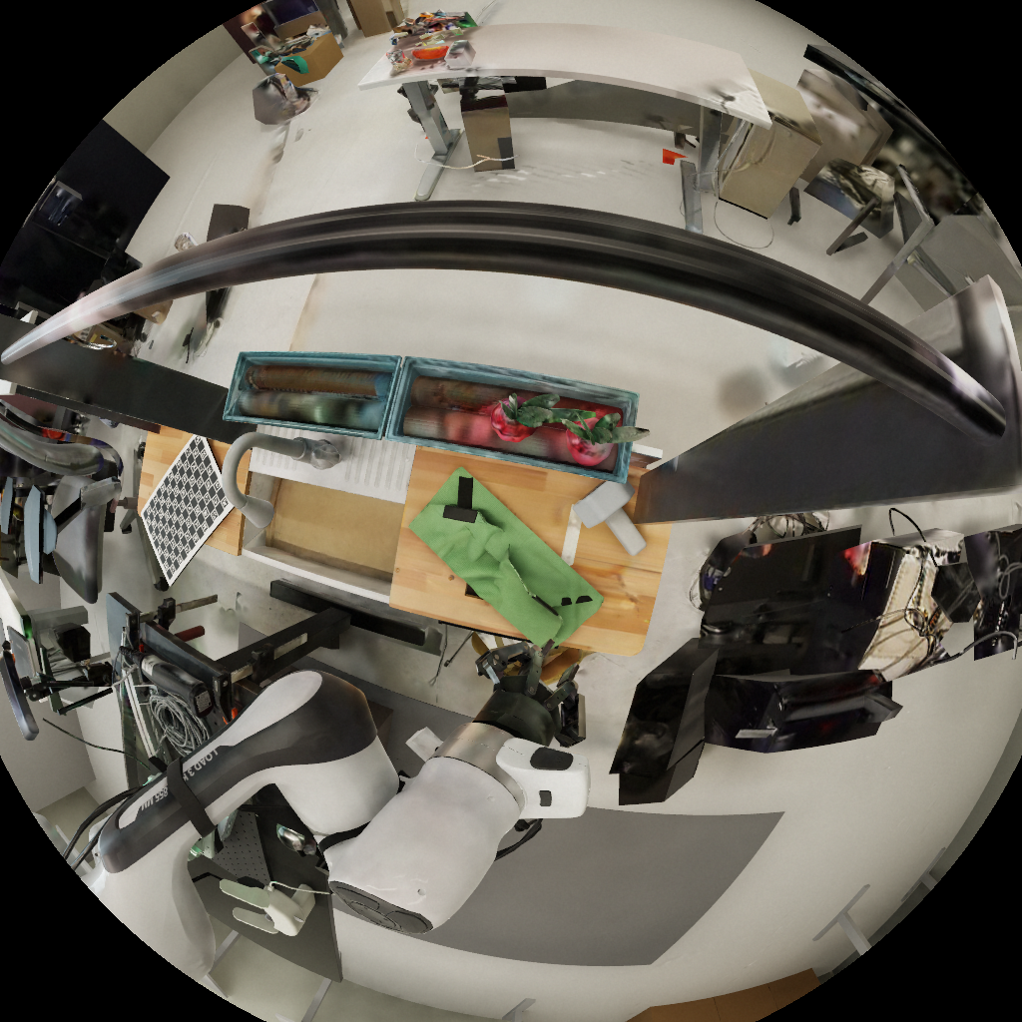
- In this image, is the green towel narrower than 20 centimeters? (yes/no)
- yes
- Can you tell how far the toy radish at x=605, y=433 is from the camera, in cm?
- 34.1 centimeters
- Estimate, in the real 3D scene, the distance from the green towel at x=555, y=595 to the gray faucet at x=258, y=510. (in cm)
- 42.5 centimeters
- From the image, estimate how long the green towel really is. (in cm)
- 28.9 centimeters
